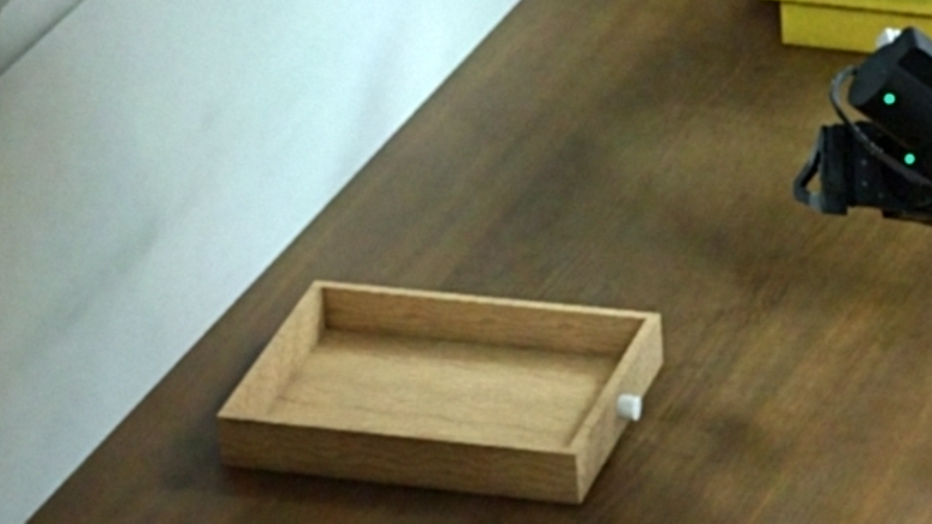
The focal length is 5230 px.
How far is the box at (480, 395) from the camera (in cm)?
403.5
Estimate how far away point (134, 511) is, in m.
3.908
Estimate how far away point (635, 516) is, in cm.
385.4
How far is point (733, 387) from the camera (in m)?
4.018
